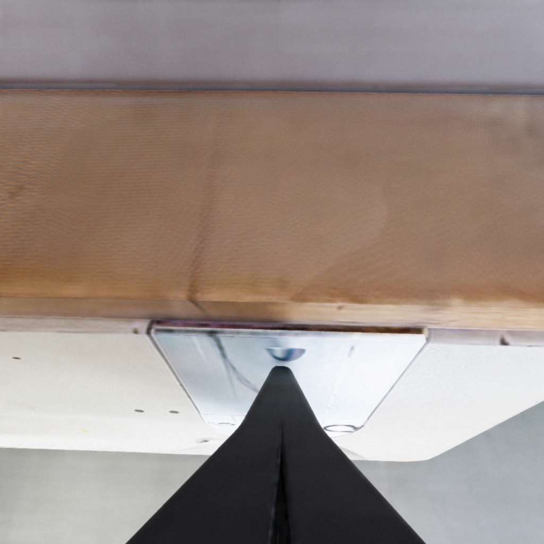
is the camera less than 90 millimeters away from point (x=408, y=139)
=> Nope.
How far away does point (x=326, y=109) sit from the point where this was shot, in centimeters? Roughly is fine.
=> 12 centimeters.
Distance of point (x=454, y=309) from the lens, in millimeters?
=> 88 millimeters.
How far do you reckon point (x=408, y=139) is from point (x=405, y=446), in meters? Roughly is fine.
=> 0.15 meters.
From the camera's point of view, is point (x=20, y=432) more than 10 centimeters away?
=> Yep.
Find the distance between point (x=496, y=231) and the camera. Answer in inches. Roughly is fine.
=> 4 inches.
